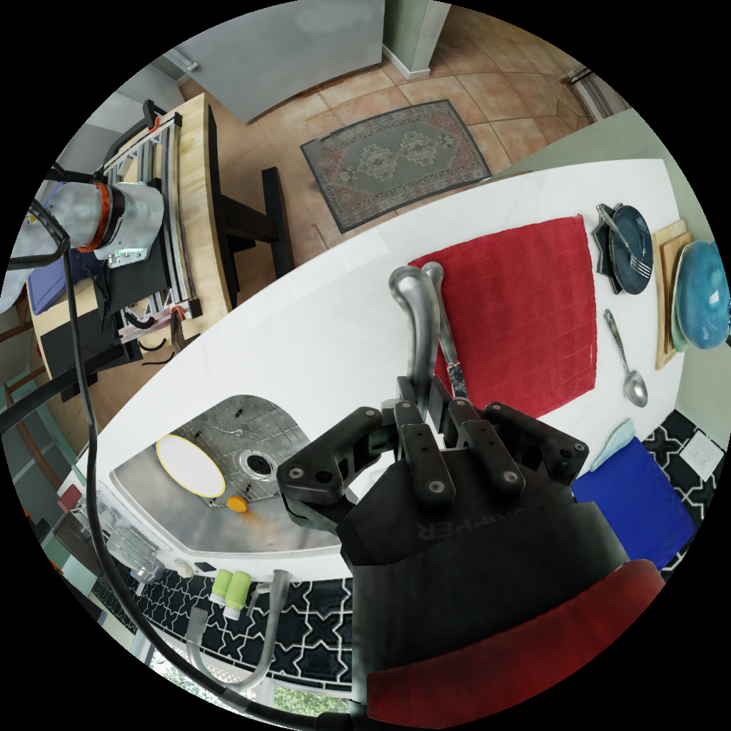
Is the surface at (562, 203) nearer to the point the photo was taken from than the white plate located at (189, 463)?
yes
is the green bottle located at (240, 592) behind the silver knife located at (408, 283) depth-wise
yes
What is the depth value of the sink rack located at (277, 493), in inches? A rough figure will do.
Roughly 27in from the viewpoint.
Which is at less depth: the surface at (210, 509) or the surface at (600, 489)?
The surface at (600, 489) is in front.
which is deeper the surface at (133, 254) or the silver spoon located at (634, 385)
The surface at (133, 254) is deeper.
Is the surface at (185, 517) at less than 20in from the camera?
no
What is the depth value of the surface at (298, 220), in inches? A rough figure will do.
Approximately 40in.
